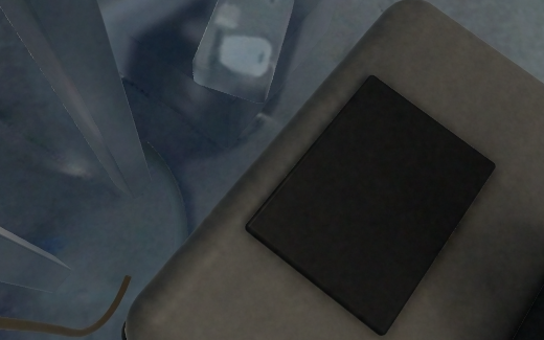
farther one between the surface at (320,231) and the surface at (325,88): The surface at (325,88)
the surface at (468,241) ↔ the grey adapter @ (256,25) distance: 300 millimeters
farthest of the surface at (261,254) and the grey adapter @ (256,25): The grey adapter @ (256,25)
